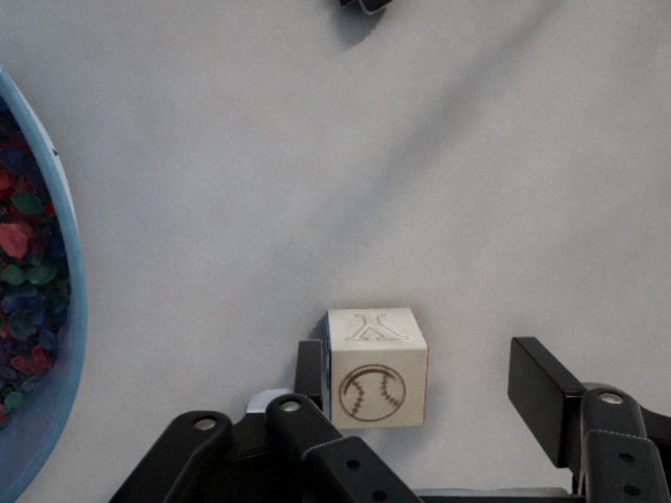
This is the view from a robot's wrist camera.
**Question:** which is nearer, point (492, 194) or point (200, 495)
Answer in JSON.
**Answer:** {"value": "point (200, 495)"}

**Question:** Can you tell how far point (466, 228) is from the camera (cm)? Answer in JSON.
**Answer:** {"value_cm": 18.2}

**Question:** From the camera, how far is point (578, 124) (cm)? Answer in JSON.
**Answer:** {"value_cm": 17.3}

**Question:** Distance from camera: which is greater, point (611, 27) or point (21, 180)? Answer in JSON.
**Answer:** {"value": "point (611, 27)"}

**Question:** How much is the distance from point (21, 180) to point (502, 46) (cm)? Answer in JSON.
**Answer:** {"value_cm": 14.2}

